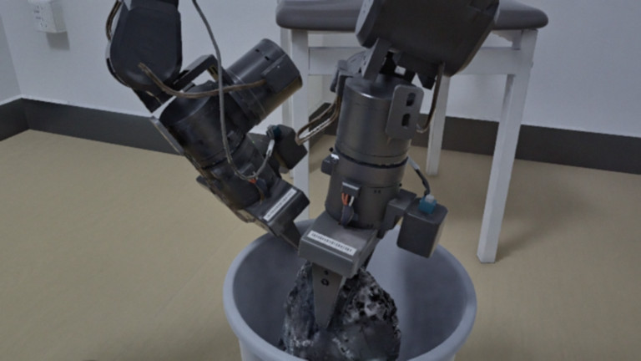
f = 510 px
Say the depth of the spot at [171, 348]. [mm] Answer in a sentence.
It's about 727 mm away.
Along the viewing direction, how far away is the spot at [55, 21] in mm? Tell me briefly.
About 1264 mm from the camera.
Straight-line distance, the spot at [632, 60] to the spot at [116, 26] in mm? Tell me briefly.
Around 1180 mm.
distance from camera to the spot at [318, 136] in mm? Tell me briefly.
Looks like 1429 mm.
